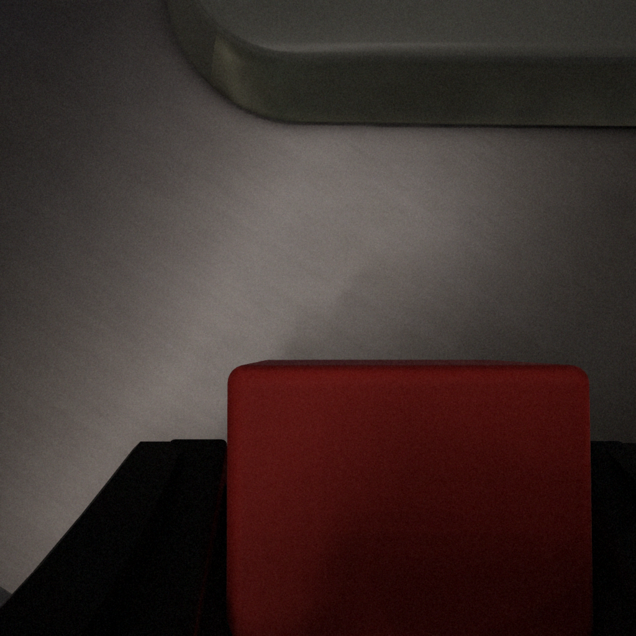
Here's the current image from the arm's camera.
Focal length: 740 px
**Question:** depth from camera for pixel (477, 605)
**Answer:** 7.1cm

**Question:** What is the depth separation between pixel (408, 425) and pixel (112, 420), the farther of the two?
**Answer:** 11.3cm

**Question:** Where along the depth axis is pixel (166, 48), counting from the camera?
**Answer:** 19.0cm

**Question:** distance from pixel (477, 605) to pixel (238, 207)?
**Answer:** 13.5cm

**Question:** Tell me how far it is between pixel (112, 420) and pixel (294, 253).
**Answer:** 6.2cm

